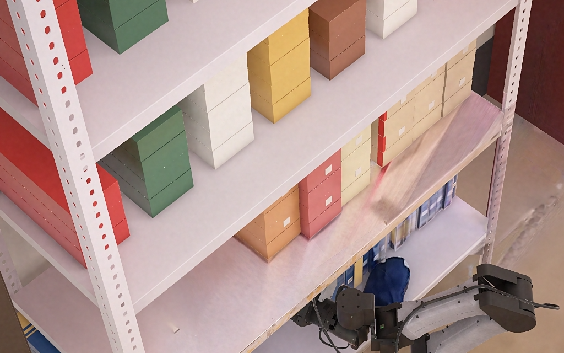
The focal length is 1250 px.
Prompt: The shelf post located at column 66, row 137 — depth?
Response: 1.53 m

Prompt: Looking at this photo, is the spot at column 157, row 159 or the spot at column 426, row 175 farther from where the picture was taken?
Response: the spot at column 426, row 175

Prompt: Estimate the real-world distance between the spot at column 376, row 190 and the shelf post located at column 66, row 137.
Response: 1.04 m

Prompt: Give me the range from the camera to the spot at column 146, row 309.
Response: 2.32 m

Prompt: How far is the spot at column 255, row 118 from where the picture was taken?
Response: 2.10 m

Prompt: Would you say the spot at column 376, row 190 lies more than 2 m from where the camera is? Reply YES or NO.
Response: YES

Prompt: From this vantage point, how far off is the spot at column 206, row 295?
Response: 2.33 m

